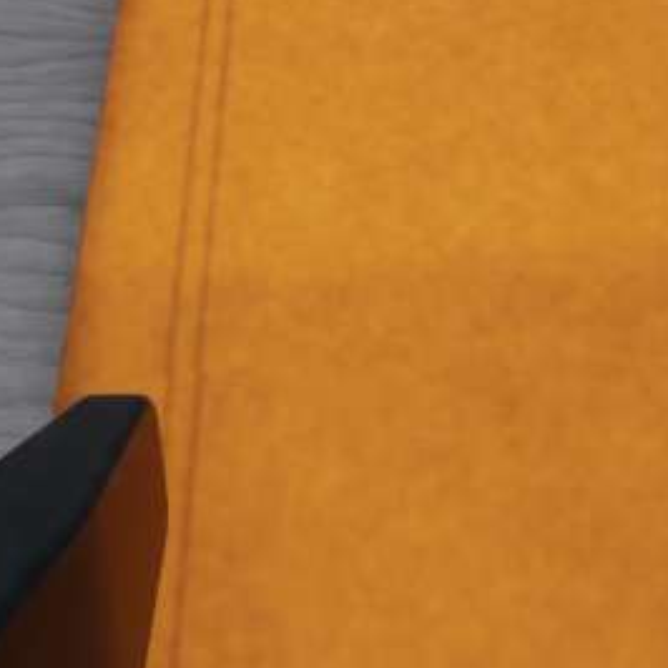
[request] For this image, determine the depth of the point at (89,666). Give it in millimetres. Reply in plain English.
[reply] From where the picture was taken, the point at (89,666) is about 68 mm away.
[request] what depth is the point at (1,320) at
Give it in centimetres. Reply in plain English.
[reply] Seen from the camera, the point at (1,320) lies at a depth of 18.2 cm.
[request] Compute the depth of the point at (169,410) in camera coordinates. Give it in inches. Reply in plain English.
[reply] The depth of the point at (169,410) is 6.6 in.
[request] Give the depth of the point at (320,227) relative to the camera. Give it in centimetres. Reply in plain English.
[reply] Seen from the camera, the point at (320,227) lies at a depth of 17.9 cm.
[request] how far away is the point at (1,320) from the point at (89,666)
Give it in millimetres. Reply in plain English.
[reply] A straight line from the point at (89,666) to the point at (1,320) would be 121 mm long.
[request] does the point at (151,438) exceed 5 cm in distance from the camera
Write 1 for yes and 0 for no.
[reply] 1
